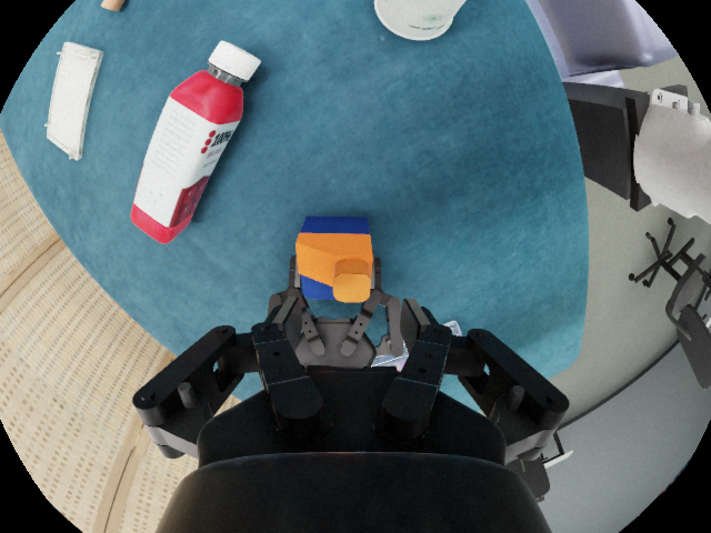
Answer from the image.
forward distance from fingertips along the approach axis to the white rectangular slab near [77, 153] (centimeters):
8.0
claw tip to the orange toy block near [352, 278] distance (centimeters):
4.2
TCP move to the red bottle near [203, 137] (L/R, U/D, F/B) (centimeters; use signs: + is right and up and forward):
(-11.3, +12.1, +4.3)
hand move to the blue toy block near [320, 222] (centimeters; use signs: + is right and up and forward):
(-3.0, +4.4, +11.4)
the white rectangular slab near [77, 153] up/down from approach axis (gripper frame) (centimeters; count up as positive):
+16.2
